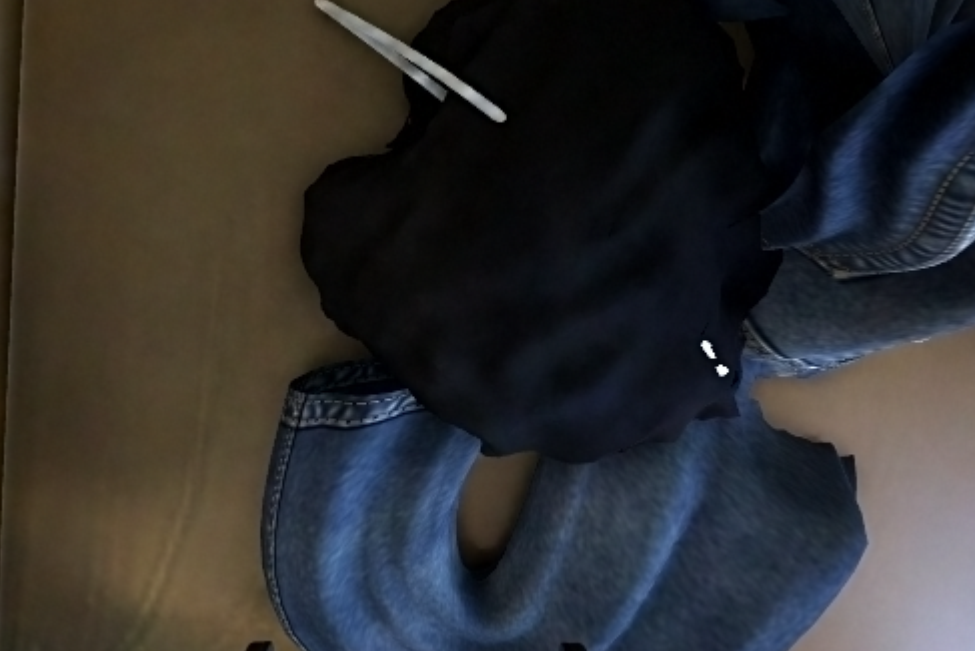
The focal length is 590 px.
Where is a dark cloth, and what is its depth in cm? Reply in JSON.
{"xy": [595, 207], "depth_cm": 19.4}
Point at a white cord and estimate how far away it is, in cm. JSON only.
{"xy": [347, 21], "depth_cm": 24.2}
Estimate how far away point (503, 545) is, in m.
0.314
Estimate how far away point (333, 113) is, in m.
0.272
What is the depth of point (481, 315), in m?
0.210
